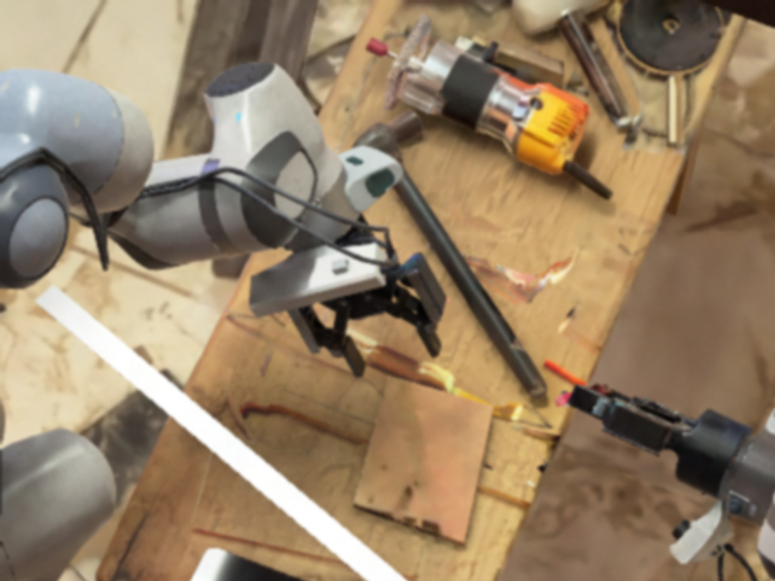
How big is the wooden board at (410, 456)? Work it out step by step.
True size ≈ 11.0 cm
Edges: (370, 445), (479, 475)
Apparent size = √((479 - 370)² + (475 - 445)²) = 113 px
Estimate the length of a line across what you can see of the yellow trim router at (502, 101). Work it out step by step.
True size ≈ 23.7 cm
Edges: (367, 45), (582, 134)
Apparent size = √((582 - 367)² + (134 - 45)²) = 233 px
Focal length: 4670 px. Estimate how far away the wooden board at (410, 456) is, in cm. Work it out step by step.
Depth = focal length · true size / apparent size = 4670 · 11.0 / 113 = 454.6 cm
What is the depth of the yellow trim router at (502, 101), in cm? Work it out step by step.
Depth = focal length · true size / apparent size = 4670 · 23.7 / 233 = 475.0 cm
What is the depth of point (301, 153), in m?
4.245
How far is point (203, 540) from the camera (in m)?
4.484
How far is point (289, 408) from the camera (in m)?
4.551
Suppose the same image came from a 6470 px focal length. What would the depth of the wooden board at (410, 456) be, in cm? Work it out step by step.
Depth = focal length · true size / apparent size = 6470 · 11.0 / 113 = 629.8 cm
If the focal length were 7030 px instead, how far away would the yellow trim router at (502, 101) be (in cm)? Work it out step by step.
Depth = focal length · true size / apparent size = 7030 · 23.7 / 233 = 715.1 cm
